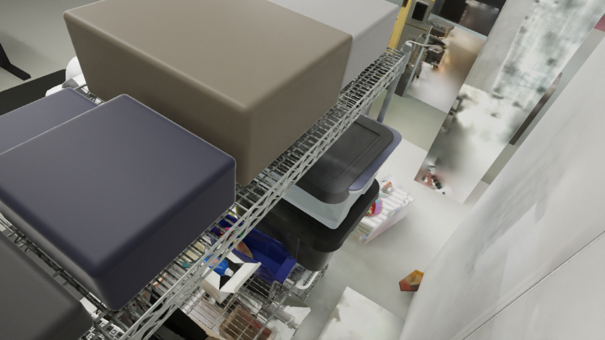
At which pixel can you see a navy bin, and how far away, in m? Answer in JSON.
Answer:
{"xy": [87, 187], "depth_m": 0.497}

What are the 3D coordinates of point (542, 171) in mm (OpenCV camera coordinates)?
(764, 5, 1136)

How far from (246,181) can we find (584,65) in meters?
1.324

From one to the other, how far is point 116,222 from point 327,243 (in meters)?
0.892

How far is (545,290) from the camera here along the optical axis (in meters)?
0.753

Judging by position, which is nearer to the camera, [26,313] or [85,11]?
[26,313]

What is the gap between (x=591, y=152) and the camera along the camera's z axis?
2.849 feet

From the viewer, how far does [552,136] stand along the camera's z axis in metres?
1.216

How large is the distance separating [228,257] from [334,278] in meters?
1.147

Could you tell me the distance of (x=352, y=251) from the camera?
2479 millimetres

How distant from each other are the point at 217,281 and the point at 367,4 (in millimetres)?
1044

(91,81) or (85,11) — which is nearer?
(85,11)

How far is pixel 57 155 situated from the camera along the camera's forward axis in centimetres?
52.9

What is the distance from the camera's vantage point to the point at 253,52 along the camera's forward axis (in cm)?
67.5

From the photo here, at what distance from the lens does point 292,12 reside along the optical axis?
82.6 cm

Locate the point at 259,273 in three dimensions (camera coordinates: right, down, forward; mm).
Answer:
(-173, 418, 1437)

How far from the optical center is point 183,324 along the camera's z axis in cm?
108.4

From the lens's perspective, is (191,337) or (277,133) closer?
(277,133)
